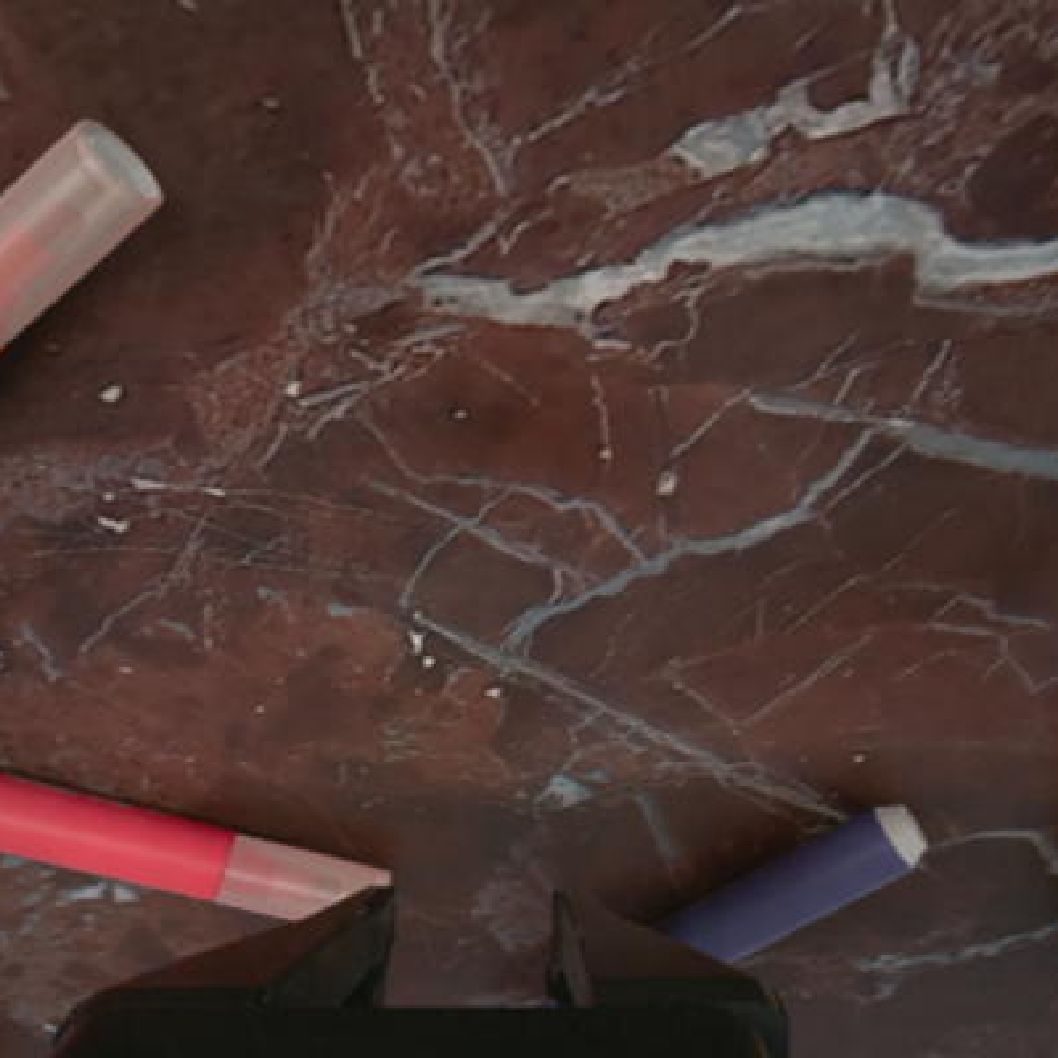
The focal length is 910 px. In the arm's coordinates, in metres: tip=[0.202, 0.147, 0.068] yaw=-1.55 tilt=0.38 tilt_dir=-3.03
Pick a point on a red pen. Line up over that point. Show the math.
Red pen: at (22, 829)
Going straight down, the gripper lands at: (483, 775)
Error right in the image ≈ -0.093 m
Error up in the image ≈ 0.002 m
Image right, in the arm's axes = (cos(yaw), sin(yaw)) = (cos(-1.55), sin(-1.55)) = (0.021, -1.000)
Image up, in the arm's axes = (-sin(yaw), cos(yaw)) = (1.000, 0.021)
Move = error right × image right + error up × image up = -0.093 × (0.021, -1.000) + 0.002 × (1.000, 0.021) = (0.000, 0.093) m
Target = tip + move = (0.202, 0.147) + (0.000, 0.093) = (0.202, 0.240) m
Distance to move = √(0.000² + 0.093²) = 0.093 m
Lined up before moving (within 0.02 m)? 0.093 ≥ 0.02, so no
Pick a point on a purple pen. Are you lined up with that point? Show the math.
Purple pen: at (718, 921)
Going straight down, the gripper lands at: (483, 775)
Error right in the image ≈ 0.053 m
Error up in the image ≈ -0.036 m
Image right, in the arm's axes = (cos(yaw), sin(yaw)) = (cos(-1.55), sin(-1.55)) = (0.021, -1.000)
Image up, in the arm's axes = (-sin(yaw), cos(yaw)) = (1.000, 0.021)
Move = error right × image right + error up × image up = 0.053 × (0.021, -1.000) + (-0.036) × (1.000, 0.021) = (-0.035, -0.054) m
Target = tip + move = (0.202, 0.147) + (-0.035, -0.054) = (0.167, 0.093) m
Distance to move = √((-0.035)² + (-0.054)²) = 0.064 m
Lined up (within 0.02 m)? 0.064 ≥ 0.02, so no
